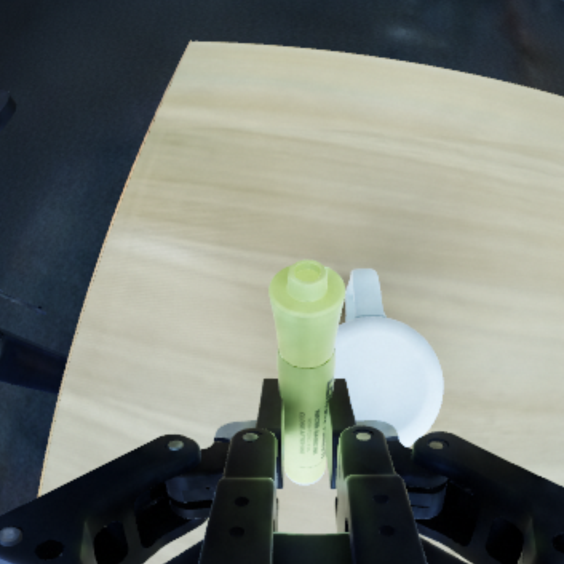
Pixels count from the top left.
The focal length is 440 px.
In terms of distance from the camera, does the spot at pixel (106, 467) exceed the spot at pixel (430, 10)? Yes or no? no
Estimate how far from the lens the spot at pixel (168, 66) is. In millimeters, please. 1404 mm
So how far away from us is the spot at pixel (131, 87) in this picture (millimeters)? 1381 mm
